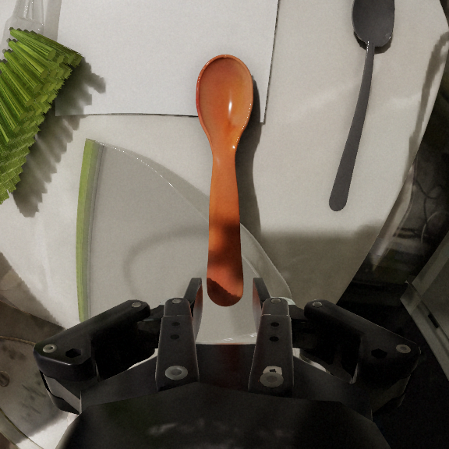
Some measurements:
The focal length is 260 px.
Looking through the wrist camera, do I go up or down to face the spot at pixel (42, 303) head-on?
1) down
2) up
1) down
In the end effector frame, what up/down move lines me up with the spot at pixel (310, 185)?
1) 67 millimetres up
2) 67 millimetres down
1) 67 millimetres up
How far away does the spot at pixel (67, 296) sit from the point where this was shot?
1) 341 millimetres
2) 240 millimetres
2) 240 millimetres
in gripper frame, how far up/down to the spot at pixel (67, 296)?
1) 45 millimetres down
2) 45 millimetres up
1) 45 millimetres down
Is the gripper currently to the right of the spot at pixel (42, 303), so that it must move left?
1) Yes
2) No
1) Yes
